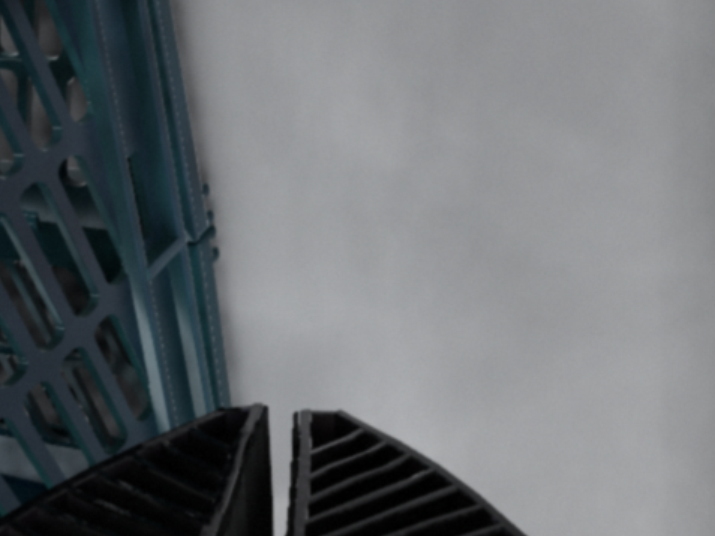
Which is further off, the surface at (486, 65) or the surface at (475, 348)? My answer is the surface at (475, 348).
hey which is further back, the surface at (706, 139) or the surface at (183, 160) The surface at (183, 160) lies farther out.
In three-dimensional space, how far apart are the surface at (486, 65) and the surface at (183, 160) (cm)? They're about 5.4 cm apart.
I want to know how far the surface at (450, 216) is from the camera. (in cm) I'd estimate 18.2 cm.
